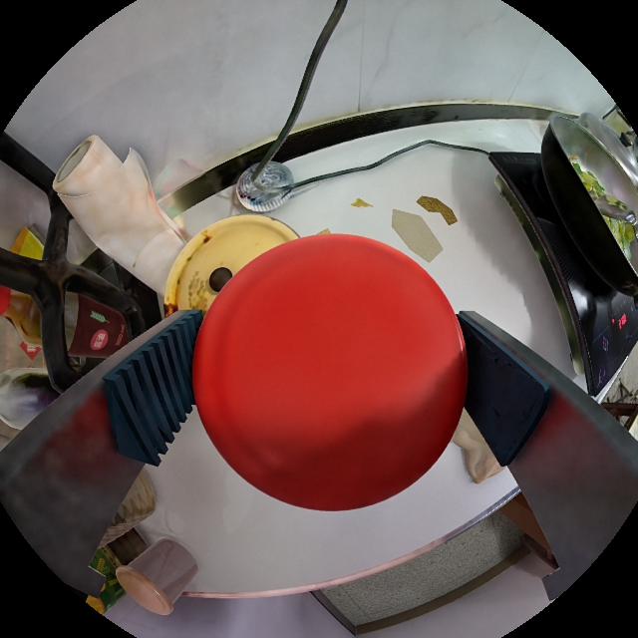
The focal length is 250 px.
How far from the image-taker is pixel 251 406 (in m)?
0.05

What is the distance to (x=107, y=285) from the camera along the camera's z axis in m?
0.20

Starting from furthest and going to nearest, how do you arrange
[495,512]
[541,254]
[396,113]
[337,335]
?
[495,512]
[396,113]
[541,254]
[337,335]

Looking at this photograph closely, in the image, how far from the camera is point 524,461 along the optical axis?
0.03m

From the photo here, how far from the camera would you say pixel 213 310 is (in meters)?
0.06

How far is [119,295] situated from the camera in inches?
8.52

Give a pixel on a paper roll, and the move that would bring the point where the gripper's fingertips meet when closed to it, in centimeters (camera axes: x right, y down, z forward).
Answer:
[121,208], offset (-21.1, -12.5, 11.7)

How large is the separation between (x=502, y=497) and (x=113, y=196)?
594 millimetres

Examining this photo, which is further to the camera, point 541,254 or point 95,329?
point 541,254

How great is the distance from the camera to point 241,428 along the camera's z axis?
53 millimetres

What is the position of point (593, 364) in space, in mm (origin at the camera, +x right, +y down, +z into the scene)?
(356, 59, 184)

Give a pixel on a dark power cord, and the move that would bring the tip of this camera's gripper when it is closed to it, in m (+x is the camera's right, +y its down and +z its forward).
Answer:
(302, 96), offset (-0.013, -0.157, 0.048)

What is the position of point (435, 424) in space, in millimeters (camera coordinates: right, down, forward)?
(27, 24, 50)

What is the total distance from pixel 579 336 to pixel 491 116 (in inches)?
19.19

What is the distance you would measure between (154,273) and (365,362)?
0.31 metres

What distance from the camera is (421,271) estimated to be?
62 millimetres

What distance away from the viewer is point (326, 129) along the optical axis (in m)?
0.30

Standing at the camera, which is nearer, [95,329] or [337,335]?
[337,335]

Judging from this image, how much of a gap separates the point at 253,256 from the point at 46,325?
193 millimetres
